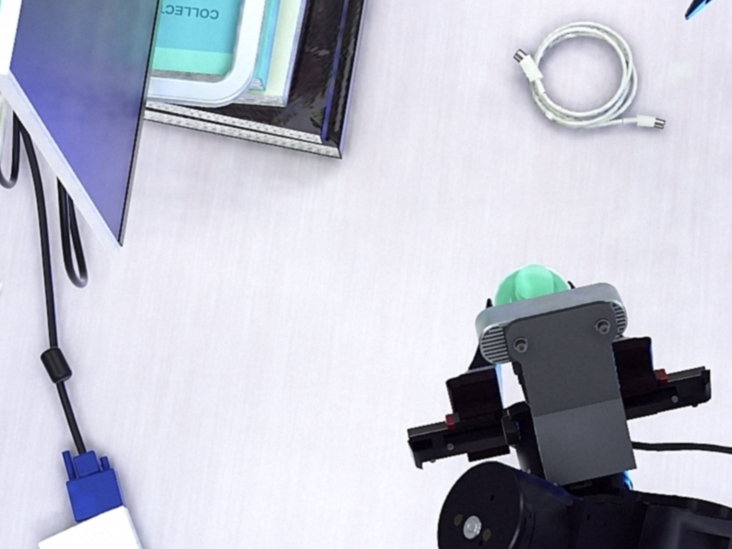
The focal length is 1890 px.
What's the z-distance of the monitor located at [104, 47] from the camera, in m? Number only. 1.00
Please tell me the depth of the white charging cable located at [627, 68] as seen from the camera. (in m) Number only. 1.30
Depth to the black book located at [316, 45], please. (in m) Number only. 1.28
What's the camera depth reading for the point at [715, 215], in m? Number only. 1.28
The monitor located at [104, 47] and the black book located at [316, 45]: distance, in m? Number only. 0.30
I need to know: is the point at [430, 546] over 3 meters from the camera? no
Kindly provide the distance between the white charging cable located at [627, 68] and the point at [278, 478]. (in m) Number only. 0.37
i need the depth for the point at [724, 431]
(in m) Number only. 1.25
